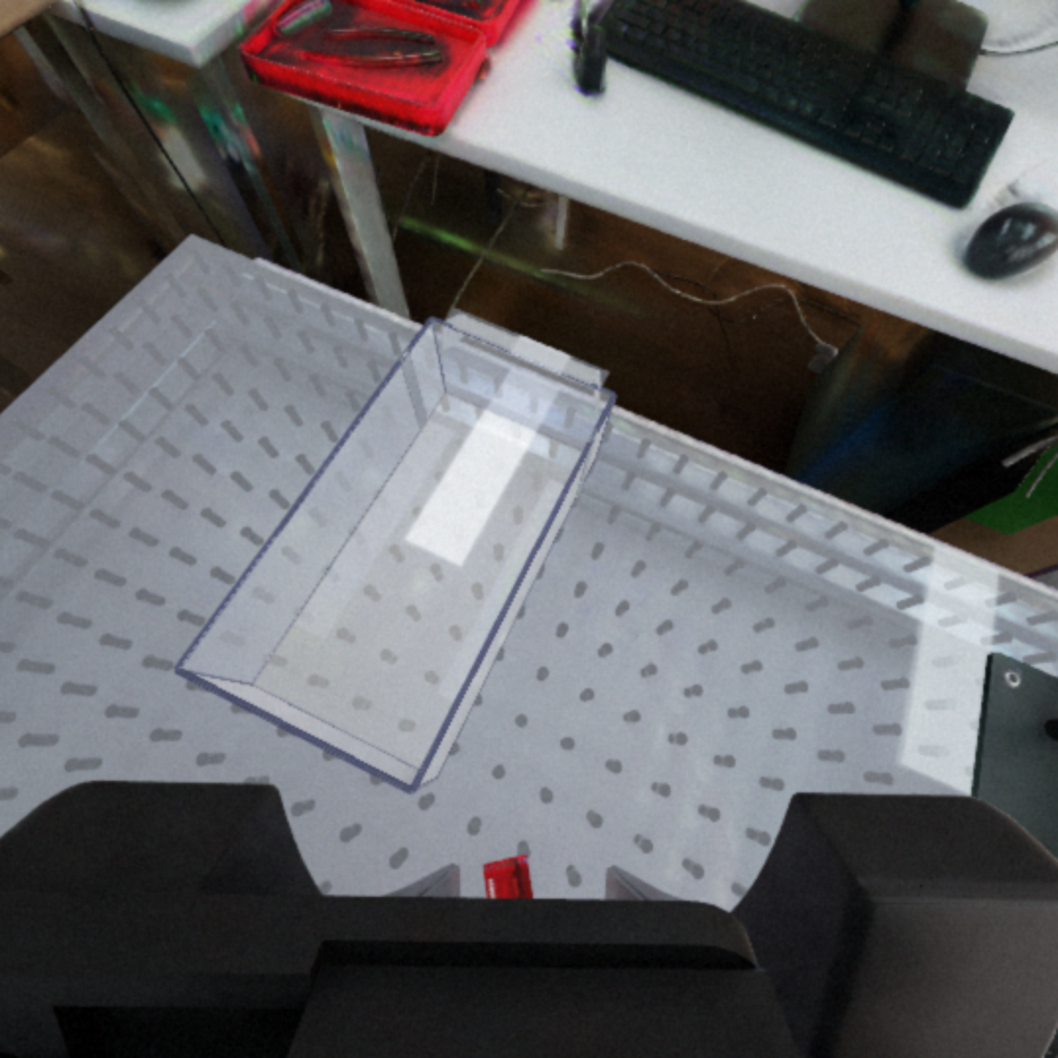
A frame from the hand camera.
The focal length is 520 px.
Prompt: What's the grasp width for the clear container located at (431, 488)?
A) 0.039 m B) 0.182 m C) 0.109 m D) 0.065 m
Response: C

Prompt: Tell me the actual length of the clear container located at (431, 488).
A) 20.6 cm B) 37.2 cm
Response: A

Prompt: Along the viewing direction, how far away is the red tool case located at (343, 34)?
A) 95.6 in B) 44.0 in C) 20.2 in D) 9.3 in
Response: C

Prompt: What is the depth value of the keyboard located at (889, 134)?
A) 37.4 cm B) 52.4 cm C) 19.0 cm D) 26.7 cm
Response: B

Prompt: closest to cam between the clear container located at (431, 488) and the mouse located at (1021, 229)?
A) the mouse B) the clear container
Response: B

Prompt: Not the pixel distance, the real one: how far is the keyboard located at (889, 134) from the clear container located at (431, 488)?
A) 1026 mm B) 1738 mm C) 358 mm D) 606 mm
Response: D

